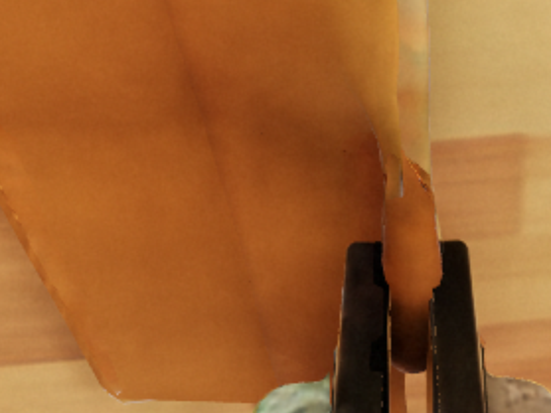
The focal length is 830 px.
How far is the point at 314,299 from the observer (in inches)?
6.65

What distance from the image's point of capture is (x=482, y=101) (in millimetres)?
165

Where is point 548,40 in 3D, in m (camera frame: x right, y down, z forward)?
(0.053, -0.032, 0.154)

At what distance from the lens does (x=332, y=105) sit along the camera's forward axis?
5.10 inches

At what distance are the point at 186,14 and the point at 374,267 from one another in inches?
2.00

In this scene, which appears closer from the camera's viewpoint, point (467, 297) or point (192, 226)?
point (467, 297)

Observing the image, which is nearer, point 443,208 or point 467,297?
point 467,297

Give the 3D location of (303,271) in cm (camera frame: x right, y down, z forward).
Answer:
(0.6, 1.3, 16.5)

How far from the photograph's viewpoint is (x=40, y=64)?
6.02 inches

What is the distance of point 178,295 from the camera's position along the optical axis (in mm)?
188

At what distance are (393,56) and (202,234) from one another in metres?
0.073

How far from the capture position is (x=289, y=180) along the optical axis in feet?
0.492

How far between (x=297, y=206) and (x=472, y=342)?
4.8 centimetres

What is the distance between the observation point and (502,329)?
211 mm

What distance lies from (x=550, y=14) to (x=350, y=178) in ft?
0.167

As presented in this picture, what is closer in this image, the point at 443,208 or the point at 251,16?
the point at 251,16

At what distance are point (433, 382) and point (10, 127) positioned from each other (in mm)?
96

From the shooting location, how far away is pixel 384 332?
0.119 metres

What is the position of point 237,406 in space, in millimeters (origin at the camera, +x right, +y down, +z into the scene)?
(-10, 56, 238)

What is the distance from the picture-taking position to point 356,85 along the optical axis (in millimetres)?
119

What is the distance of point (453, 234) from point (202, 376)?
0.230 ft
